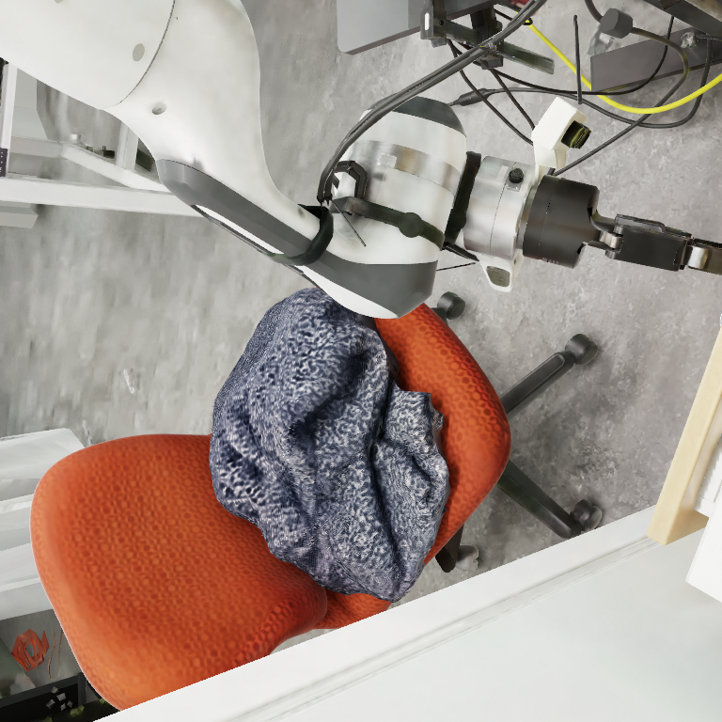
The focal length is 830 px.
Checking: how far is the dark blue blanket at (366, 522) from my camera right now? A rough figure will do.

Roughly 1.3 meters

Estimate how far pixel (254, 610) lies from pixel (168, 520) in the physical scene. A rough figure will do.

Roughly 0.2 meters

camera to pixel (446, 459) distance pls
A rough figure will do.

Roughly 1.3 meters

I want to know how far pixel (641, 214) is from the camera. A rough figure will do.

Roughly 1.6 meters

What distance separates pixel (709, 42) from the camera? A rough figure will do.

Roughly 1.3 meters

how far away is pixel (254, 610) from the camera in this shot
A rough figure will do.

Roughly 1.3 meters

